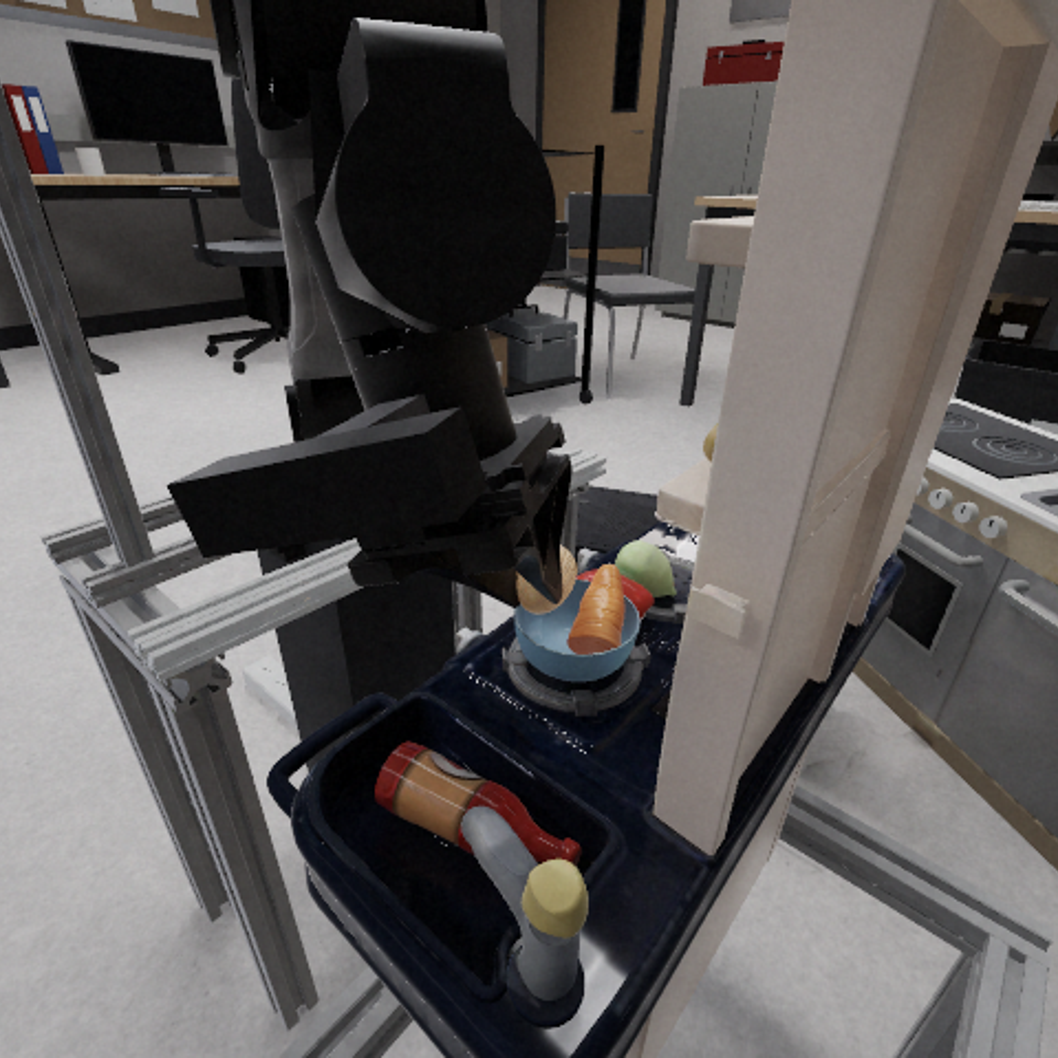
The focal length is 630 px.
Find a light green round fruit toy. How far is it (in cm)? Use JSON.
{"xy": [646, 558], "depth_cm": 41.2}
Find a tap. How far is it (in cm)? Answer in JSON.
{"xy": [554, 944], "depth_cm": 20.4}
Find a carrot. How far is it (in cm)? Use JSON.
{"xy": [600, 605], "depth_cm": 35.5}
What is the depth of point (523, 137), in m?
0.159
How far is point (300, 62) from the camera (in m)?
0.197
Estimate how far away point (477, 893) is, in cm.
28.0
